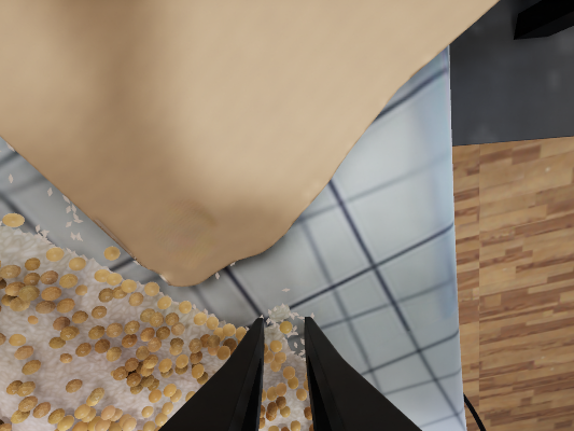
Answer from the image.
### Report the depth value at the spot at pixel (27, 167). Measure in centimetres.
8.9 centimetres

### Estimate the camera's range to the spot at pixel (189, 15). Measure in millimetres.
71 millimetres

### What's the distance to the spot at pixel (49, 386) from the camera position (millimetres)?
105 millimetres

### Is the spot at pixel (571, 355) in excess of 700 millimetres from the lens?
yes

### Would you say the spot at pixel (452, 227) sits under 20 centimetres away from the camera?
yes

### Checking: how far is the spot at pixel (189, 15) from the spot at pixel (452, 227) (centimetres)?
13.0 centimetres

